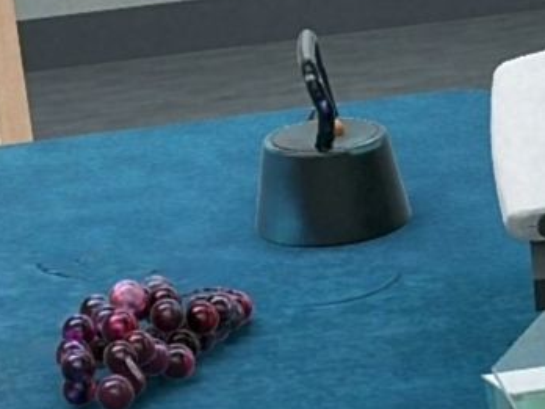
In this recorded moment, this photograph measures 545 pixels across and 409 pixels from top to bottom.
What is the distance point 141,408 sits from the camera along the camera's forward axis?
189.1 centimetres

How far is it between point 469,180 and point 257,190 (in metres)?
0.13

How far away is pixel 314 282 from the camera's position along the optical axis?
6.760ft

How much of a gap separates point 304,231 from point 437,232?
0.08 metres

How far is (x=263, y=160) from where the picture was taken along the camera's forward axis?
214.1 cm

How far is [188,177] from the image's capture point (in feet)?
7.50

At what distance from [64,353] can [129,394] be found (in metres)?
0.05

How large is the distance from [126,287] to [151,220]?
0.27m

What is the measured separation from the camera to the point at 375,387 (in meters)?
1.89

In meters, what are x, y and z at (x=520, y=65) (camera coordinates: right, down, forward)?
(0.088, -0.049, 1.259)

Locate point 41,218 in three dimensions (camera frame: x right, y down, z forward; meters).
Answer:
(-0.145, 0.009, 2.234)

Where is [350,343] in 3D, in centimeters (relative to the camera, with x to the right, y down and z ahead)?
(4.3, 7.6, 195.4)

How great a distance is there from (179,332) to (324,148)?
0.22m

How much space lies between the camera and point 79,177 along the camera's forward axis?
90.99 inches

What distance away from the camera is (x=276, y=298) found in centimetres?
204.0

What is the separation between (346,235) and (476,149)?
192 mm

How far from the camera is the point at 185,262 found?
6.957 ft

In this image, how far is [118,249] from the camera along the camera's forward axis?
7.077 feet
